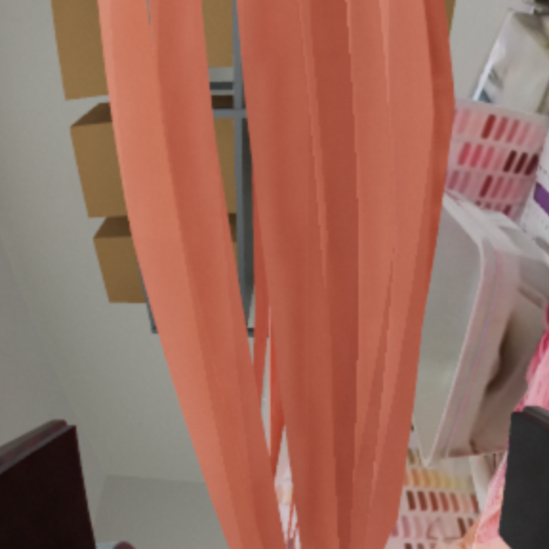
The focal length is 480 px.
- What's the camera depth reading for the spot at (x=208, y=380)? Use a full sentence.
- The camera is separated from the spot at (x=208, y=380) by 4.1 centimeters.
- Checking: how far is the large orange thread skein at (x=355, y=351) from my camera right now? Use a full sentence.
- The camera is separated from the large orange thread skein at (x=355, y=351) by 5.4 centimeters.
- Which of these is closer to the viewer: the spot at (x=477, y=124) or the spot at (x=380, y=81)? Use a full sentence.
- Of the spot at (x=477, y=124) and the spot at (x=380, y=81), the one in front from the camera's view is the spot at (x=380, y=81).
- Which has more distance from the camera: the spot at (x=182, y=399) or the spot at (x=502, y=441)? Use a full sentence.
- As for the spot at (x=502, y=441) and the spot at (x=182, y=399), the farther away is the spot at (x=502, y=441).
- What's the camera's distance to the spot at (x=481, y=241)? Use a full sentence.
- Along the camera's viewing axis, the spot at (x=481, y=241) is 36.7 centimeters out.
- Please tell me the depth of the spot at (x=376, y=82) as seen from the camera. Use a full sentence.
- The spot at (x=376, y=82) has a depth from the camera of 5.2 centimeters.
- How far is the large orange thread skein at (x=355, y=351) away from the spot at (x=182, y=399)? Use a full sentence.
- The actual distance between the large orange thread skein at (x=355, y=351) and the spot at (x=182, y=399) is close to 2.1 centimeters.
